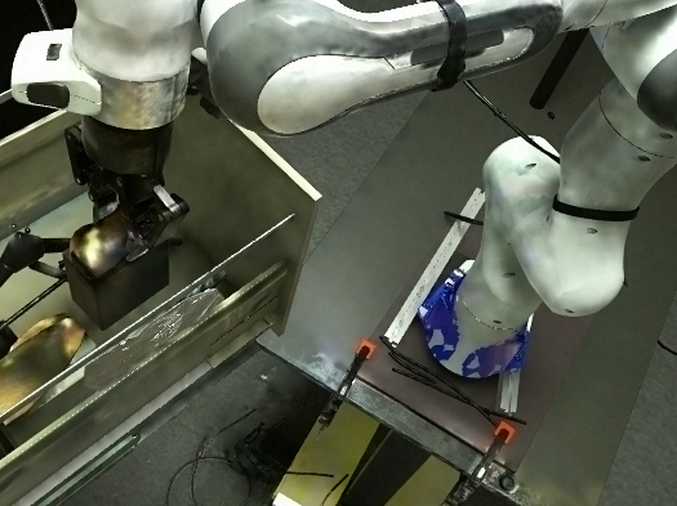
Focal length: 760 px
<question>Depth reading at the clear bag at (147, 337)? Use cm.</question>
<answer>72</answer>
<question>Estimate how far the spot at (499, 383) lies from the spot at (419, 321) in the physical scene. Use cm.</question>
<answer>16</answer>
<question>what depth is the spot at (511, 397) at
Use cm.</question>
<answer>124</answer>
<question>Guess how far the spot at (419, 321) is from the lens. Use cm.</question>
<answer>131</answer>
<question>Tell me the distance between the camera and the spot at (499, 383). Use cm.</question>
<answer>127</answer>
<question>Please tell me the depth of the spot at (649, 337) as seen from the camera. Use cm.</question>
<answer>139</answer>
